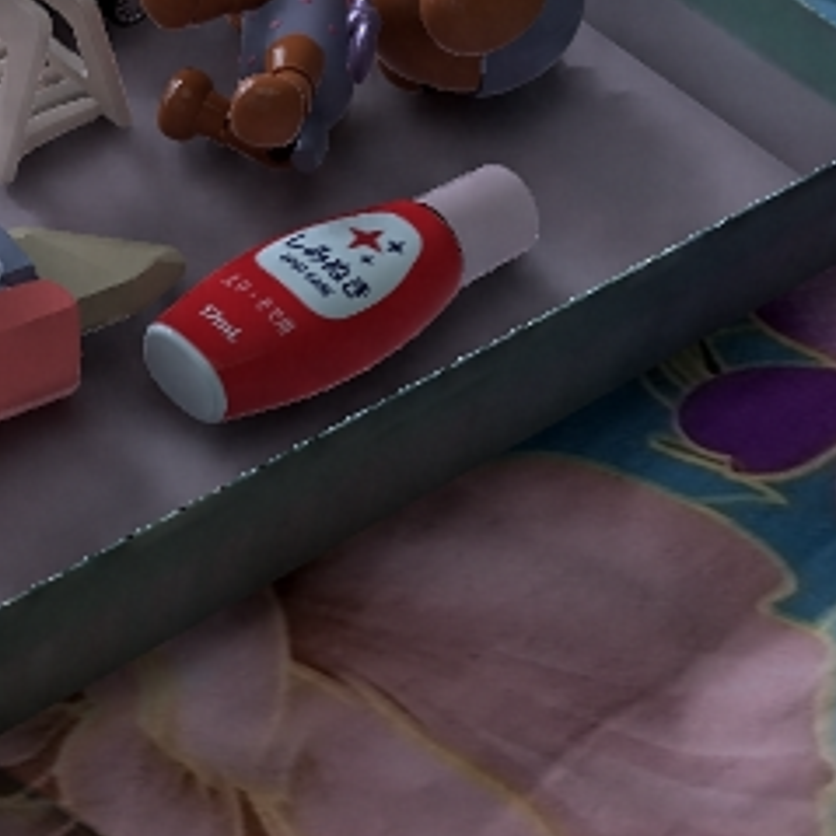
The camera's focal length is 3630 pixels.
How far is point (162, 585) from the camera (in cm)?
56.3
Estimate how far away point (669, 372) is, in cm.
62.6
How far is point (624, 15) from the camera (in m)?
0.682
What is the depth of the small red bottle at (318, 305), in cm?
64.2
